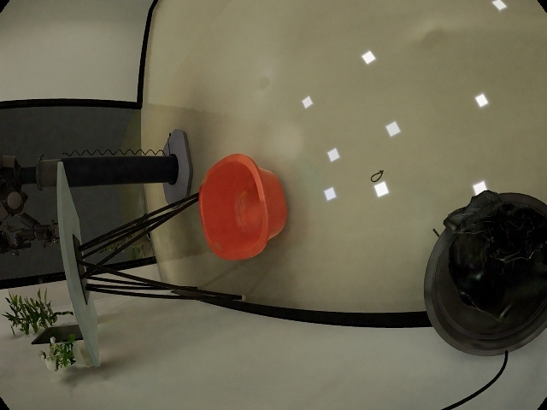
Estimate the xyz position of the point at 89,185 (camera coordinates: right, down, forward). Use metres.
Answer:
(-1.055, -0.110, 1.021)

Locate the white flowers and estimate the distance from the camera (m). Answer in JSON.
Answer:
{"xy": [85, 358], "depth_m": 0.386}

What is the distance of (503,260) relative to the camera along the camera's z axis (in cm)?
19.1

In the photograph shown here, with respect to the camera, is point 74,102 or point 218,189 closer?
point 218,189

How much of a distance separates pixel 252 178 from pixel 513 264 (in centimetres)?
85.5

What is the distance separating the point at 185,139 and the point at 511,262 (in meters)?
1.496

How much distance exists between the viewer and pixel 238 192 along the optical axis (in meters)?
0.974

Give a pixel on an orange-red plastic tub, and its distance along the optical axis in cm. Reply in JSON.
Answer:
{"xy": [256, 192], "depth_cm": 89.4}

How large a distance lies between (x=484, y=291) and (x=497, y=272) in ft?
0.135

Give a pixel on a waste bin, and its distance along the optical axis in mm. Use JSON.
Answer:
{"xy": [491, 284], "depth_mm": 236}

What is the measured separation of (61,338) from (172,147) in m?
1.305

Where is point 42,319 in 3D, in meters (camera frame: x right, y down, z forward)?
(-1.163, 0.578, 0.626)

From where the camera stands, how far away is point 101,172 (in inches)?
40.47

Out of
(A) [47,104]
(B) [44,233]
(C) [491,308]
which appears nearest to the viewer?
(C) [491,308]

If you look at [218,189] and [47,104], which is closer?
[218,189]

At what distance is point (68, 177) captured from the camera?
0.889 m

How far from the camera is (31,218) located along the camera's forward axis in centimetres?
90.8

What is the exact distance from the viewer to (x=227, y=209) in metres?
0.979

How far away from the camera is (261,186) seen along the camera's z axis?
652 millimetres

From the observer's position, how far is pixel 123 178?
1.141 m

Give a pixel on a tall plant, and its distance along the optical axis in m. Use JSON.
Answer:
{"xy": [38, 315], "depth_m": 0.628}
